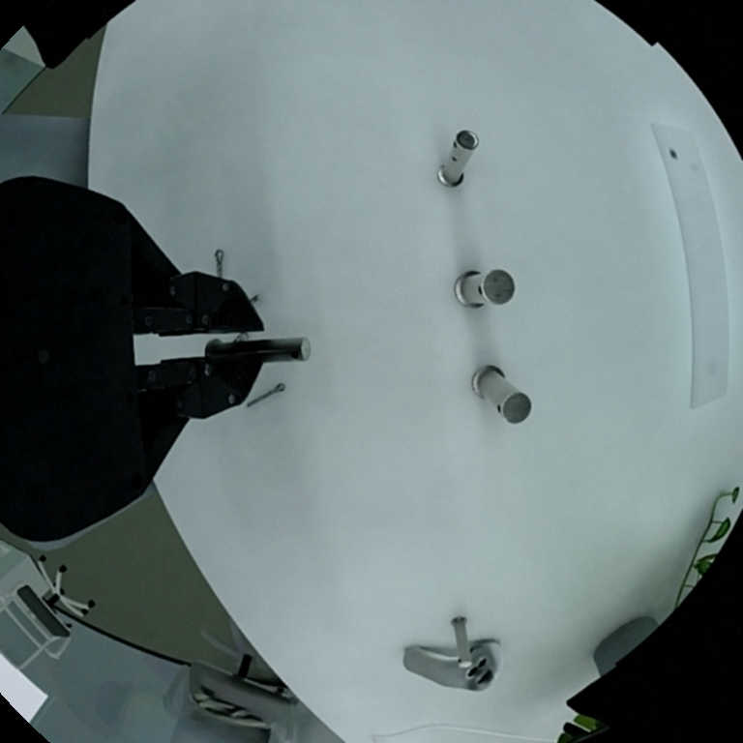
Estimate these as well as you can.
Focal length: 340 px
* **the white strip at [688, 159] L/R of the fingertips:** Right.
* **end effector aim correction toward the grey curved handle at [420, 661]:** Right by 127 millimeters, down by 373 millimeters.
